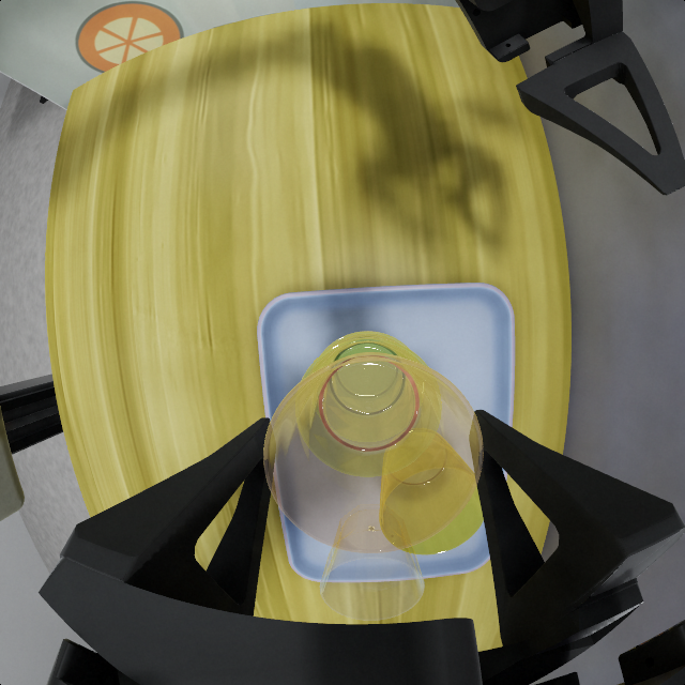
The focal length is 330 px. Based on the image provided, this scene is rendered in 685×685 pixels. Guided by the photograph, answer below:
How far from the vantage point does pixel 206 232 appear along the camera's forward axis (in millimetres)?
283

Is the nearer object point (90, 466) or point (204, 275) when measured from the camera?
point (204, 275)

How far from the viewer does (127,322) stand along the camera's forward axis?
29.8 centimetres

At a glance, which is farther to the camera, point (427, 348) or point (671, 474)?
point (427, 348)

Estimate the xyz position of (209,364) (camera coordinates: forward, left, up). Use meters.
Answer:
(0.295, 0.125, -0.021)

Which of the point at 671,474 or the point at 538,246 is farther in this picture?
the point at 538,246

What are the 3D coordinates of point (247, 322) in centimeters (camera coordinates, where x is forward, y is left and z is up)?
(28.8, 8.4, 1.8)

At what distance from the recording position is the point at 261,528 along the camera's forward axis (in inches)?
3.70

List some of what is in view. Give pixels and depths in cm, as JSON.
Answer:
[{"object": "pink glass cup", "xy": [377, 490], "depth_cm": 13.8}]

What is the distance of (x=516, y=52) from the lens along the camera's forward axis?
0.095 metres

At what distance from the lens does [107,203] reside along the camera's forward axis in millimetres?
287

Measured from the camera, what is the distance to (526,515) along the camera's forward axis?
289 millimetres

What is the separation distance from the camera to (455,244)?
0.884ft

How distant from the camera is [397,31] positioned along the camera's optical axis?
0.248 metres

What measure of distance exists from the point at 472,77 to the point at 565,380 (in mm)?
322

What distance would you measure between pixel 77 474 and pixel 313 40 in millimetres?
606

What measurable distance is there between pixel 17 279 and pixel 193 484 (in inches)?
77.76

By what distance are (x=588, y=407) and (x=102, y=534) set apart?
33.4cm
